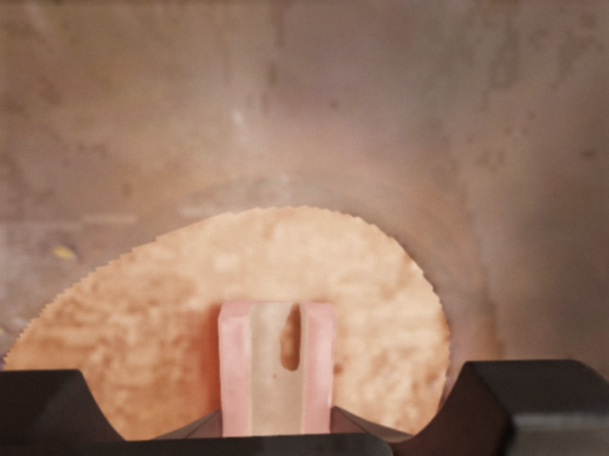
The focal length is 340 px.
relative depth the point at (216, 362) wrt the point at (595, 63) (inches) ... 2.4
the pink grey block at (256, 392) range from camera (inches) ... 6.0
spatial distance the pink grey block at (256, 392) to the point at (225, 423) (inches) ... 0.7
